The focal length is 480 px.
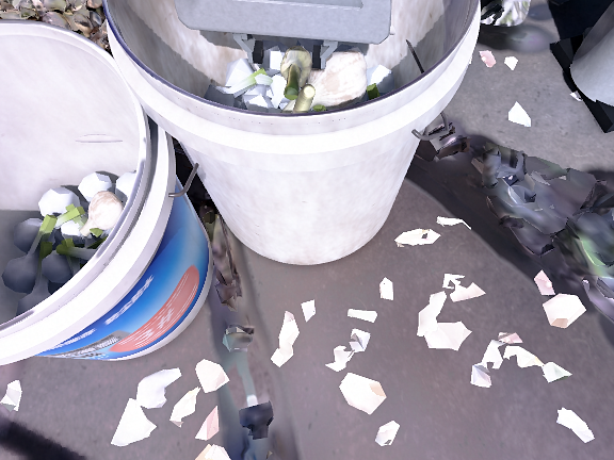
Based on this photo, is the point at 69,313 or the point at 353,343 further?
the point at 353,343

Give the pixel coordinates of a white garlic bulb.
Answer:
(113, 208)

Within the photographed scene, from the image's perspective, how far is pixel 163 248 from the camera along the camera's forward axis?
447 mm

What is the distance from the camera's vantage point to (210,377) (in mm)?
605

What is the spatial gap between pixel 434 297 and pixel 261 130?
38.3 cm

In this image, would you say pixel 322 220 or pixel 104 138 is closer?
pixel 322 220

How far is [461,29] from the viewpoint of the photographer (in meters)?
0.40

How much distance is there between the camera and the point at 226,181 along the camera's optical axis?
1.490 feet

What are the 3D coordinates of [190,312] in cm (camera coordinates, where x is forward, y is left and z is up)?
(60.7, 14.7, -10.4)

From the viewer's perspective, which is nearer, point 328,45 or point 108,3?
point 108,3

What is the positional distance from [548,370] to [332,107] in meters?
0.42

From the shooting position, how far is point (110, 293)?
36.5 cm

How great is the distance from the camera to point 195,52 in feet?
1.84

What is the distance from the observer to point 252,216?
0.52 metres

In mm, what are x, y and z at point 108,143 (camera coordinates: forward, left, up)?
(586, 240, 105)

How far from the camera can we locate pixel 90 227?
0.58m

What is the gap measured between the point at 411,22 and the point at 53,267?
0.50 meters

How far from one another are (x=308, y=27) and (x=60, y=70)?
0.24 meters
